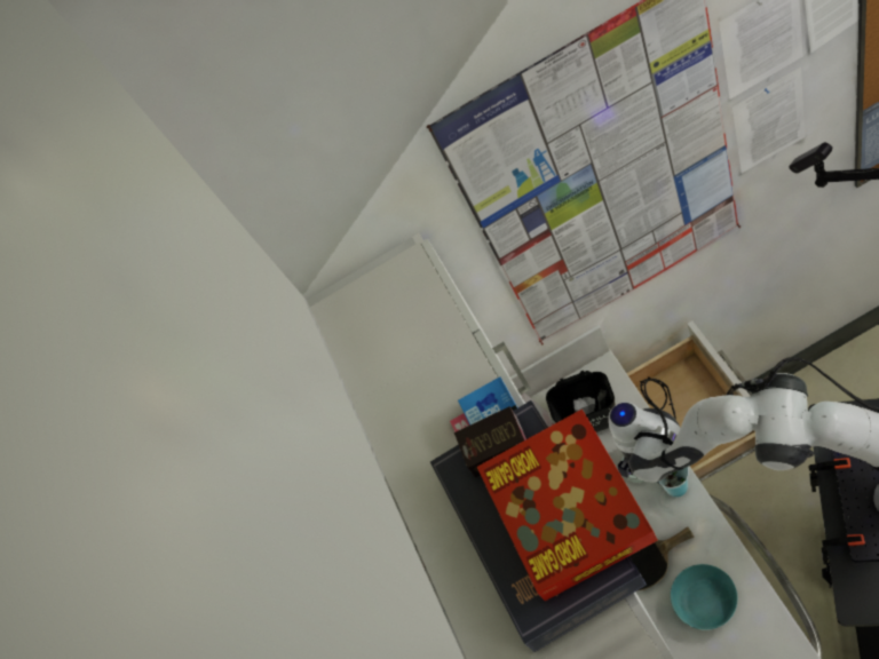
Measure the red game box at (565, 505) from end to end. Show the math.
Physical span ≈ 27.4 cm
Edges: (529, 438), (600, 570)
Apparent span = √((600 − 529)² + (570 − 438)²) = 150 px
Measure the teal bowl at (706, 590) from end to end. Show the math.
Physical span ≈ 17.1 cm
Edges: (670, 597), (738, 597)
Apparent span = 738 − 670 = 68 px
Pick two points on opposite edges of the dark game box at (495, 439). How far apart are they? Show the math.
Physical span ≈ 12.5 cm
Edges: (462, 456), (521, 427)
Apparent span = √((521 − 462)² + (456 − 427)²) = 66 px
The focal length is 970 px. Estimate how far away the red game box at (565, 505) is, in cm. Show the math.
Distance = focal length × physical span / apparent span = 970 × 27.4 / 150 = 177.2 cm
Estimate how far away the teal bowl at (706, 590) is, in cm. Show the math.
Distance = focal length × physical span / apparent span = 970 × 17.1 / 68 = 243.9 cm
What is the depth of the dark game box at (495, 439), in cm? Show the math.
Distance = focal length × physical span / apparent span = 970 × 12.5 / 66 = 183.7 cm
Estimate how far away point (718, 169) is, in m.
2.598
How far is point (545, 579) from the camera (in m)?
1.668
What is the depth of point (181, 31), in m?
1.697
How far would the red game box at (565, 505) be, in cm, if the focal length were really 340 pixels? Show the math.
Distance = focal length × physical span / apparent span = 340 × 27.4 / 150 = 62.1 cm
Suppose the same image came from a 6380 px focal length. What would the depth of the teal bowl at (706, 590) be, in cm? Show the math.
Distance = focal length × physical span / apparent span = 6380 × 17.1 / 68 = 1604.4 cm
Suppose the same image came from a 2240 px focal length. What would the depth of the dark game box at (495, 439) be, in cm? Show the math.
Distance = focal length × physical span / apparent span = 2240 × 12.5 / 66 = 424.2 cm
